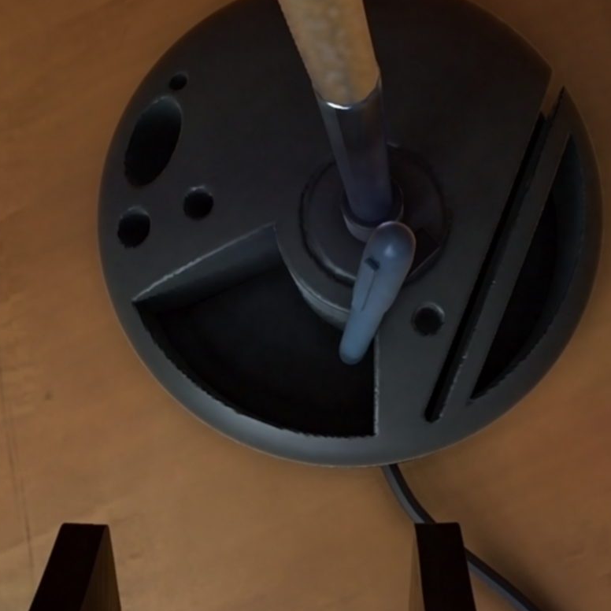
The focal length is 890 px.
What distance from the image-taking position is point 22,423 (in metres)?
0.337

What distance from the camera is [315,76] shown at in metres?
0.137

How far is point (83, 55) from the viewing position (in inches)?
14.11

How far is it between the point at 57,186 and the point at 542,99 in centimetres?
18.8

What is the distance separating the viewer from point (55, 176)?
1.153ft

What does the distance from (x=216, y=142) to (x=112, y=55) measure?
11.3 centimetres

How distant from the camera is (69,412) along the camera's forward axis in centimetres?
33.6

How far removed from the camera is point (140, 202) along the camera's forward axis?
0.912 feet

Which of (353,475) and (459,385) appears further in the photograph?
(353,475)

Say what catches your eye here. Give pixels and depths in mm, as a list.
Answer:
- black desk lamp (275, 146): 265 mm
- pen (379, 276): 181 mm

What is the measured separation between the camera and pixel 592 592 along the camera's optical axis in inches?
12.24

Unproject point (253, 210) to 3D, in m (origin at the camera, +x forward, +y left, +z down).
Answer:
(0.264, 0.015, -0.028)

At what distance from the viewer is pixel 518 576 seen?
314 mm

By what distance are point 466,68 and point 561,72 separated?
8.7cm

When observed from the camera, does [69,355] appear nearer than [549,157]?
No

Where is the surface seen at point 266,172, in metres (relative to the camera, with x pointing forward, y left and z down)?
(0.264, 0.012, -0.040)

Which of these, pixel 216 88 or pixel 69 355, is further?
pixel 69 355

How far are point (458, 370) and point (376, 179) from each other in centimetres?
8.6
